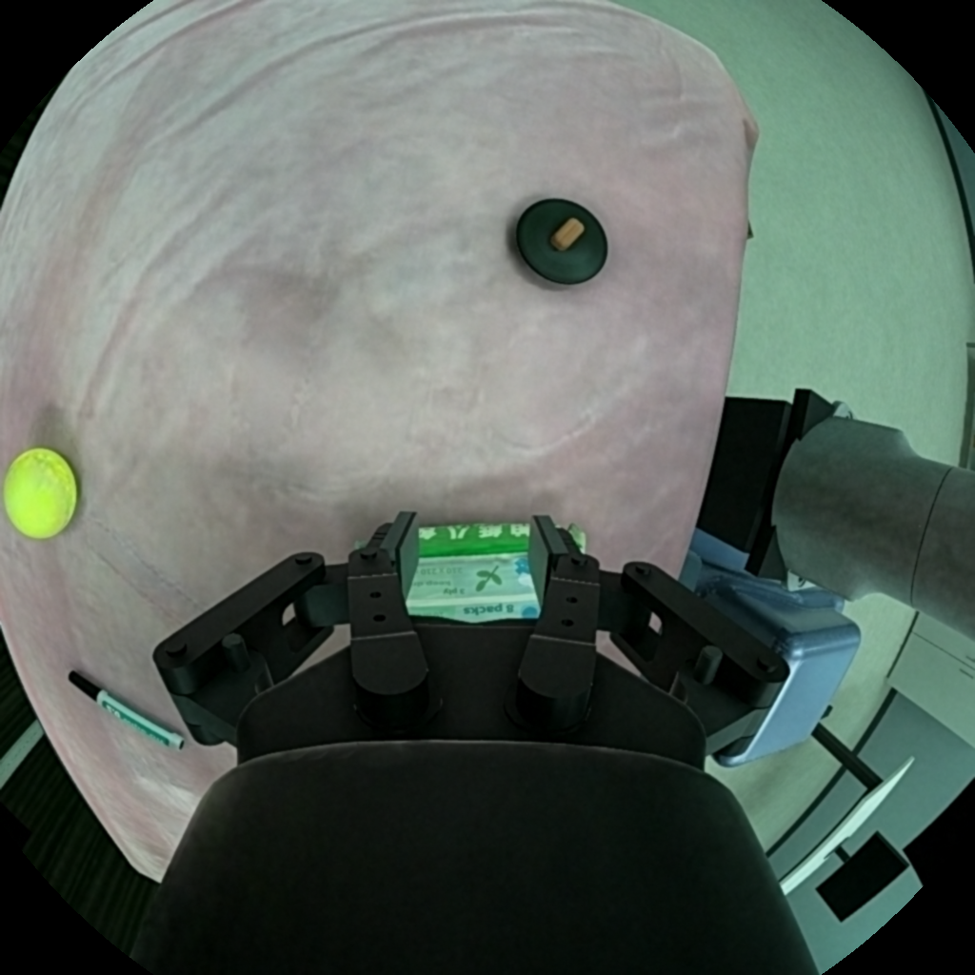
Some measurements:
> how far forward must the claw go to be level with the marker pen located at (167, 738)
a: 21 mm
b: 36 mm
b
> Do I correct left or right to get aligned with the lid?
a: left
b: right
b
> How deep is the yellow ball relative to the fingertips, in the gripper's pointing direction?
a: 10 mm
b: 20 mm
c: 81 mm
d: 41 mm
b
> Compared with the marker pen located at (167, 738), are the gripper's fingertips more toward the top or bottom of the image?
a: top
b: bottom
a
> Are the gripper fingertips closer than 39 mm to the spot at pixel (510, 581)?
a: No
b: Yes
a
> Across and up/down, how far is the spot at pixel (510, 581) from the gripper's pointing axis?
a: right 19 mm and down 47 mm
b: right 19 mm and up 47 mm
a
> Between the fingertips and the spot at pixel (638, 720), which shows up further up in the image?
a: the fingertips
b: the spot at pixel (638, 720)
a
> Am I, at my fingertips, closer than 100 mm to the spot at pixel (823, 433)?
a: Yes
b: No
b
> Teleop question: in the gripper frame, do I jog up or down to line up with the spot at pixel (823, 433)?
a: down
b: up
b
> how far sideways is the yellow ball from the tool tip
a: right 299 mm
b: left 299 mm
b
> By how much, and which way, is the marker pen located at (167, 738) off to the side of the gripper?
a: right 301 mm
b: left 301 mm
b
